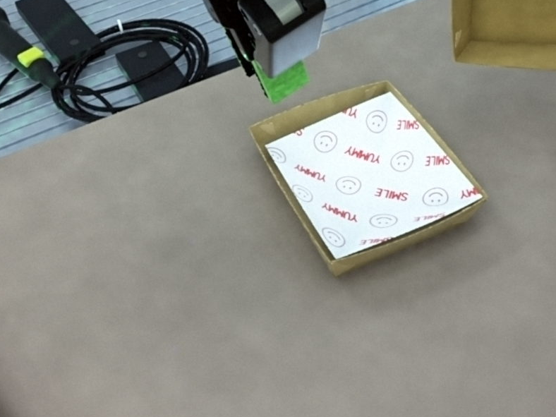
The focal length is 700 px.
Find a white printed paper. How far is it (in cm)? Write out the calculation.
Pixel: (390, 164)
Endpoints: (300, 204), (437, 144)
Size in pixels = √((437 - 300)² + (204 - 144)²) = 150 px
Actual size ≈ 11.5 cm
Depth = focal length · actual size / size in pixels = 700 · 11.5 / 150 = 53.7 cm
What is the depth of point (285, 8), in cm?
26.2
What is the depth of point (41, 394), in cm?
43.3
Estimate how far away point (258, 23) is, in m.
0.261
